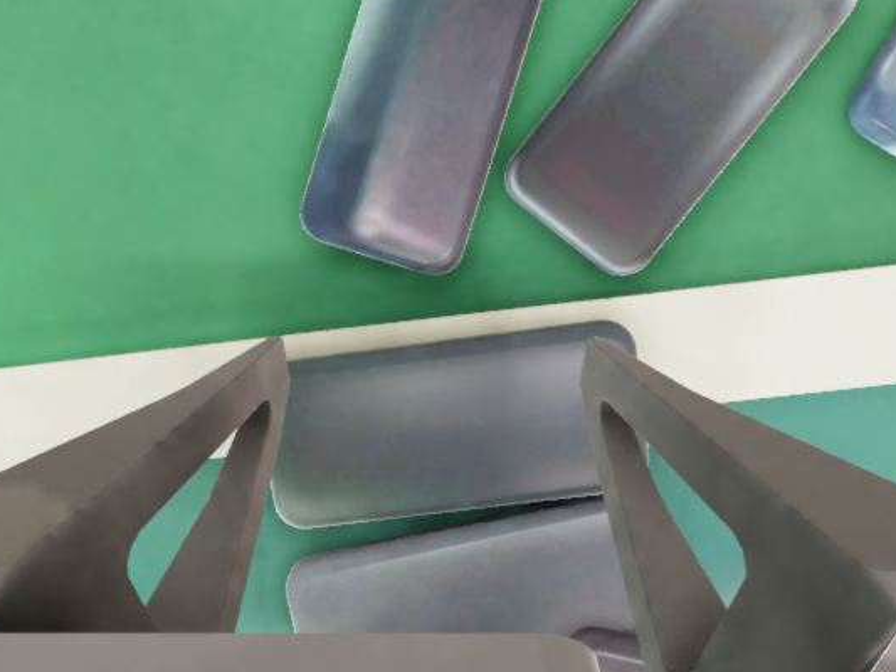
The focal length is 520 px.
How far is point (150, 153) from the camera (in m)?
0.17
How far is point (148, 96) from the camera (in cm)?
17.3
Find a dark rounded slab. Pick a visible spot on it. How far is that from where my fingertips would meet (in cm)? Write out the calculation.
Where the fingertips would meet: pixel (435, 359), depth ≈ 12.2 cm
Dark rounded slab: pixel (405, 168), depth ≈ 16.4 cm
Forward = object depth − fingertip depth = 16.4 − 12.2 = 4.2 cm
Right of the fingertips ≈ -0.9 cm
Down from the fingertips ≈ -5.4 cm
Distance = √(forward² + right² + down²) = √(4.2² + (-0.9)² + (-5.4)²) = 6.9 cm
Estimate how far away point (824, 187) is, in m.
0.17
